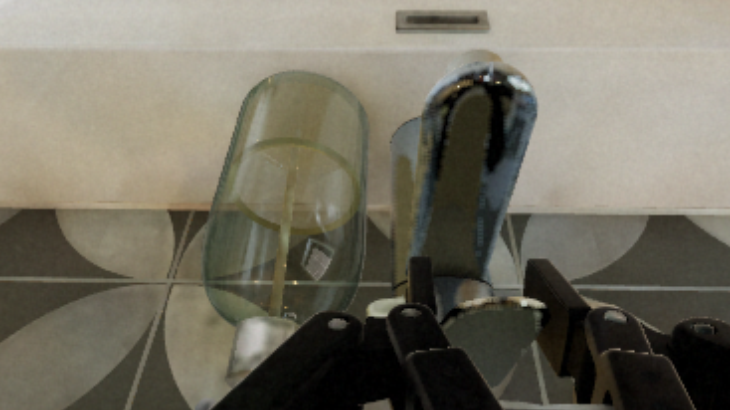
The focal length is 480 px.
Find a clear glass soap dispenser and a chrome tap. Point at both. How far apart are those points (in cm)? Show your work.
Clear glass soap dispenser: at (315, 184), depth ≈ 20.6 cm
Chrome tap: at (480, 132), depth ≈ 15.3 cm
Gap in the image plane ≈ 5.9 cm
Depth gap = 20.6 − 15.3 = 5.3 cm
Straight-line distance = √(gap in the image plane² + depth gap²) = √(5.9² + 5.3²) = 7.9 cm
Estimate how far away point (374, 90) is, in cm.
26.6
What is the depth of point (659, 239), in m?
0.323
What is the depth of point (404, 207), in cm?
24.5
